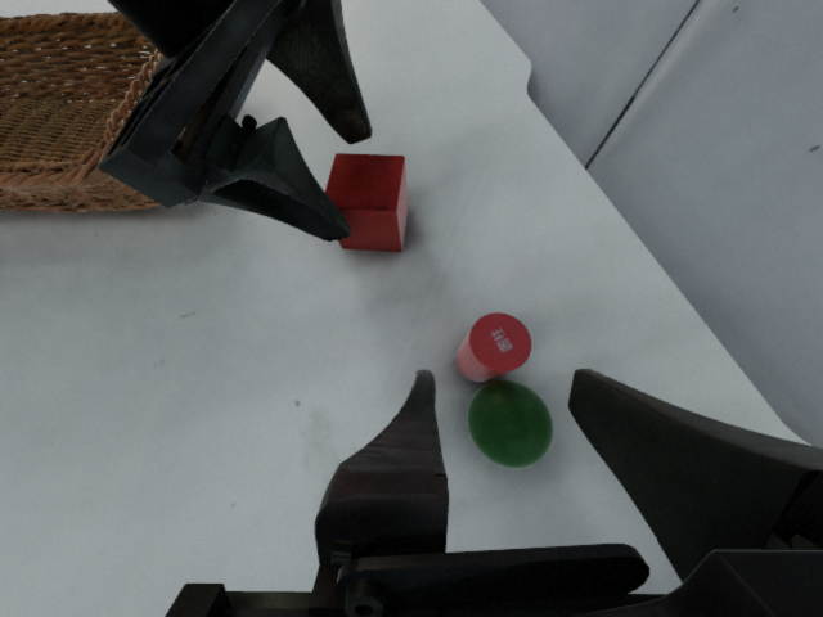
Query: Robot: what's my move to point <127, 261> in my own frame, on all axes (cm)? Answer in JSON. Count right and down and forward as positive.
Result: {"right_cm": -27.8, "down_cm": -4.1, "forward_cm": 11.8}
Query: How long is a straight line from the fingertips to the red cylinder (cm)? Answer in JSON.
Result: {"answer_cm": 2.2}
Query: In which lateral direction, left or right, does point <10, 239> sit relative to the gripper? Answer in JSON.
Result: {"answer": "left"}
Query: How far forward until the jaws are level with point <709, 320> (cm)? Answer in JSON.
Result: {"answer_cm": 9.4}
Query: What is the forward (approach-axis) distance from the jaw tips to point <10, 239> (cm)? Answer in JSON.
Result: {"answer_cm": 13.6}
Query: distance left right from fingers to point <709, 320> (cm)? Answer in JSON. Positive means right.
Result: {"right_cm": 19.5}
